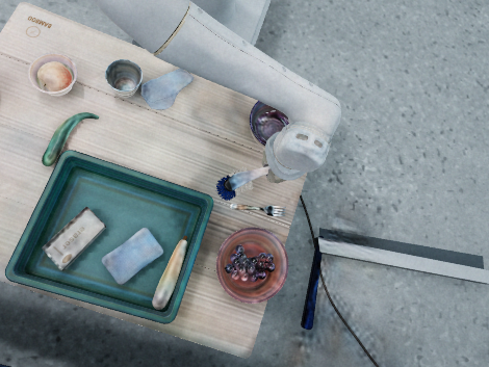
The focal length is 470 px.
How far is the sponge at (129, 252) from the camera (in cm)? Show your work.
Real size ≈ 6.7 cm
Edge pixels: (123, 243), (142, 269)
Size in the image = √((142 − 123)² + (269 − 243)²) = 32 px
Depth = focal length × real size / size in the image = 470 × 6.7 / 32 = 98.4 cm
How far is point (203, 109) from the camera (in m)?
1.16
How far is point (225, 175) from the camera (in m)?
1.12
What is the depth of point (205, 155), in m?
1.12
